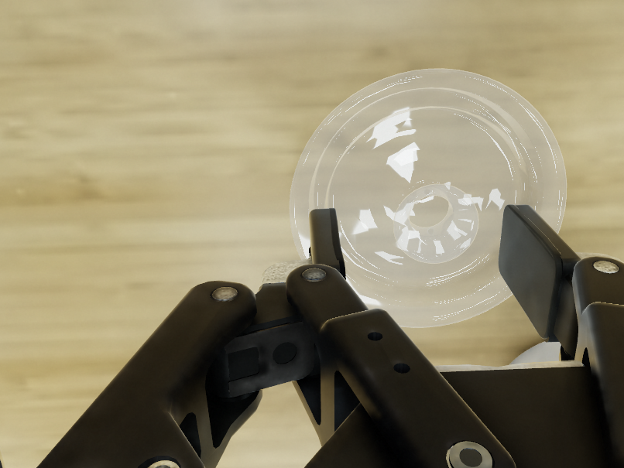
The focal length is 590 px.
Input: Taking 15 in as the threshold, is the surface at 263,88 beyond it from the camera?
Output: no
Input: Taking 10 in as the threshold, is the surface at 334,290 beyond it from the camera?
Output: no
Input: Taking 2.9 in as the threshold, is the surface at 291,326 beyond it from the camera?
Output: yes
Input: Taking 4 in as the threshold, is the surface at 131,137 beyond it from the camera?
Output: yes
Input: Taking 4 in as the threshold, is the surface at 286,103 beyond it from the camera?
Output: yes
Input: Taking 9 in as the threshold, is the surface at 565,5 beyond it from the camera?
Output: no
